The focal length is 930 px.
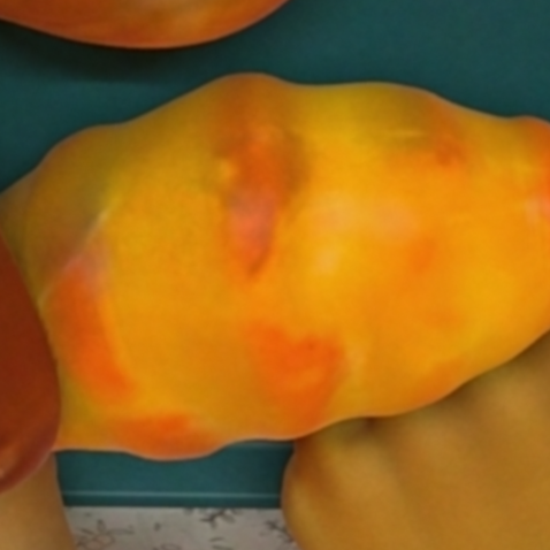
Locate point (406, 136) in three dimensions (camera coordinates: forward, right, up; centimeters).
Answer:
(14.2, 2.0, 2.1)

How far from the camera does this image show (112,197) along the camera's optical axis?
14.3cm

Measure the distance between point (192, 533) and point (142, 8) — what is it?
0.162 metres

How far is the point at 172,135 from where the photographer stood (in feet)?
0.470

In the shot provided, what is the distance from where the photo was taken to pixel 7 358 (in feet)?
0.436

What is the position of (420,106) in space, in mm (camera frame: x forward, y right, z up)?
(148, 23, 26)

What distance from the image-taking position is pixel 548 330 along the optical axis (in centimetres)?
16.6

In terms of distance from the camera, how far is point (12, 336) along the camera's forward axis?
0.134 metres

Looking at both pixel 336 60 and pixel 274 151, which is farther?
pixel 336 60

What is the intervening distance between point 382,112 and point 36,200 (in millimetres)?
55

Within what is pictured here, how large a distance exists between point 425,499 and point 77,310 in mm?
74

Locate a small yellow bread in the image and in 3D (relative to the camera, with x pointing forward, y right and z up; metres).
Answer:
[172,310], at (0.142, -0.015, -0.005)

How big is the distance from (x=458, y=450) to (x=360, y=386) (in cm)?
2.8

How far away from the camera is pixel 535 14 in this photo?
16.0 cm

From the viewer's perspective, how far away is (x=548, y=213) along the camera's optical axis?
0.145 m

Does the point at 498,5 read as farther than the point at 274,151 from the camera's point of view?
Yes

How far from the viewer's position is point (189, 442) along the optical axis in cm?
15.9
